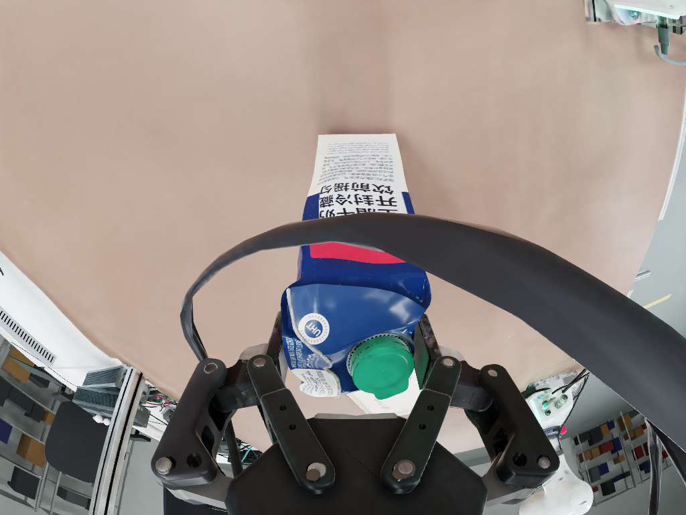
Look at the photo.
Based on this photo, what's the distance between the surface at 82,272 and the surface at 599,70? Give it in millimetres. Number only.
811
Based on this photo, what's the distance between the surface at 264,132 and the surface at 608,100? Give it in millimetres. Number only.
400
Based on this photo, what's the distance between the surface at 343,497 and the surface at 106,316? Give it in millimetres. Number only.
656
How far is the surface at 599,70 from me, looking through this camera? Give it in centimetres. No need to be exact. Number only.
23
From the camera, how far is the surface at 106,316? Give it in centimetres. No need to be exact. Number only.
52
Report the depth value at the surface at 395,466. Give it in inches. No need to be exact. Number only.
3
